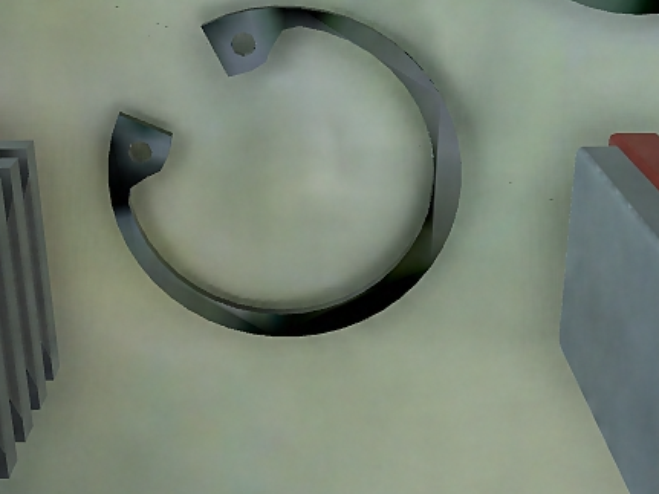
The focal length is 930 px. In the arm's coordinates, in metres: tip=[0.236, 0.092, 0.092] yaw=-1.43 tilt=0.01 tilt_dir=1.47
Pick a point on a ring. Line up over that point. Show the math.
Ring: pixel (407, 271)
Going straight down, the gripper lands at: (310, 165)
Gap right in the picture ≈ 0.009 m
Gap up in the picture ≈ -0.011 m
Picture right, in the arm's axes = (cos(yaw), sin(yaw)) = (cos(-1.43), sin(-1.43)) = (0.140, -0.990)
Picture up, in the arm's axes = (-sin(yaw), cos(yaw)) = (0.990, 0.140)
Move = gap right × picture right + gap up × picture up = 0.009 × (0.140, -0.990) + (-0.011) × (0.990, 0.140) = (-0.010, -0.010) m
Goal = tip + move = (0.236, 0.092) + (-0.010, -0.010) = (0.226, 0.082) m
Distance to move = √((-0.010)² + (-0.010)²) = 0.014 m
Lined up already (within 0.02 m)? 0.014 < 0.02, so yes
